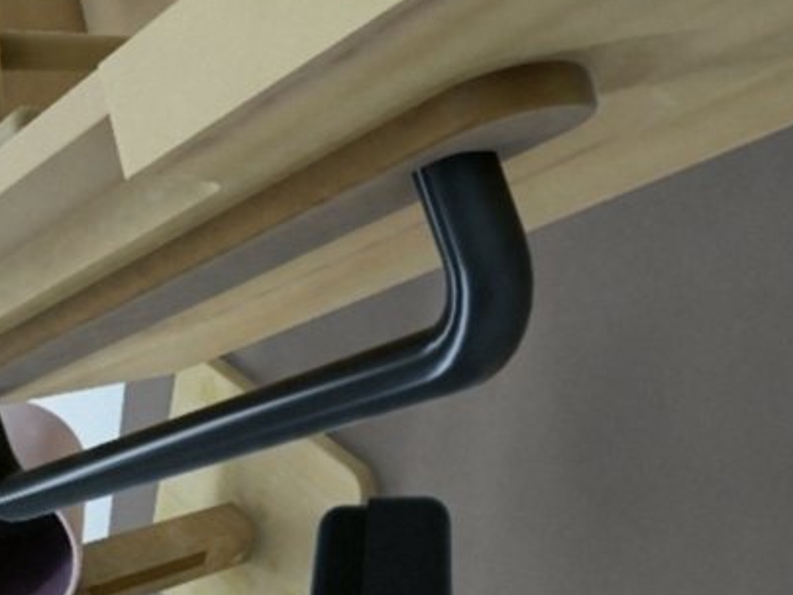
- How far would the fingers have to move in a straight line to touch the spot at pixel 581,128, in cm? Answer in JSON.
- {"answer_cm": 10.8}
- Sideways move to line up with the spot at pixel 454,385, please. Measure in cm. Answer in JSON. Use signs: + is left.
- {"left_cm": -0.7}
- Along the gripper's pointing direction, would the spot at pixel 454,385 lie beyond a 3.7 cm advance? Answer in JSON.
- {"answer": true}
